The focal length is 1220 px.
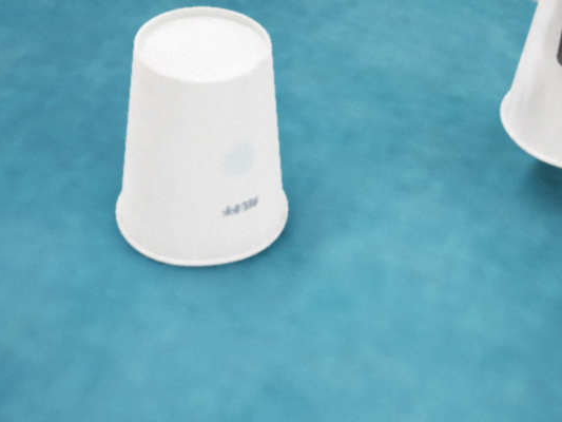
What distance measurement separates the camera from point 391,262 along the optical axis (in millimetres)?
501

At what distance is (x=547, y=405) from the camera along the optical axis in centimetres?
44.8

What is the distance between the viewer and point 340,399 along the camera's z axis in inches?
17.53

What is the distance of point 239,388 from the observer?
0.447m

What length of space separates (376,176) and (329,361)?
11.2cm

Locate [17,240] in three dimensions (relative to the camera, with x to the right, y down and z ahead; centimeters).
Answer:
(-10.8, 1.2, 50.1)

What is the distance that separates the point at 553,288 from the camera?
49.4 centimetres

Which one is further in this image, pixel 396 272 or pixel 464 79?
pixel 464 79

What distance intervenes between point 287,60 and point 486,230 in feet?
0.484

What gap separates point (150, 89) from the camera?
45.5 cm

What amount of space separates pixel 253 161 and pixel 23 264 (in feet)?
0.336

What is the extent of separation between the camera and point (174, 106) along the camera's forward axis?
45.2 cm

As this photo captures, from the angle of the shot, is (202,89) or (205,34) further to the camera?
(205,34)

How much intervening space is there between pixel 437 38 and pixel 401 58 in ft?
0.091

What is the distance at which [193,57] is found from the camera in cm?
46.4

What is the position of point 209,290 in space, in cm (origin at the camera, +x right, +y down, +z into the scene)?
(-2.8, 3.2, 48.4)

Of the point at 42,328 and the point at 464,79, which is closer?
the point at 42,328
